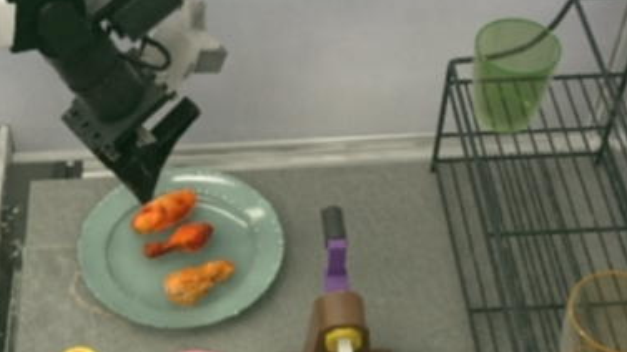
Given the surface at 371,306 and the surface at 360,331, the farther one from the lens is the surface at 371,306.
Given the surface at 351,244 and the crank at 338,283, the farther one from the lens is the surface at 351,244.
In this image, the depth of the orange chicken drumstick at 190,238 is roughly 1.204 m.
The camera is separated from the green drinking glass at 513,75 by 1.098 m.
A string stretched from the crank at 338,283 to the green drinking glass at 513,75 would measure 0.259 m.
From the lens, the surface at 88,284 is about 1.174 m away.
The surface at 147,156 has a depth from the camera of 1.048 m.
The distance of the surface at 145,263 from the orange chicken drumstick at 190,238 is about 0.059 m.
